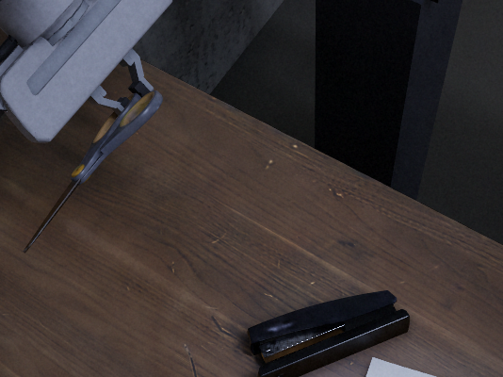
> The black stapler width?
58 millimeters.
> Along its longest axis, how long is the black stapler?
136 millimeters.
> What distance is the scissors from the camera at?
838 millimeters.
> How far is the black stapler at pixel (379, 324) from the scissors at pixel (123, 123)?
309 millimeters.
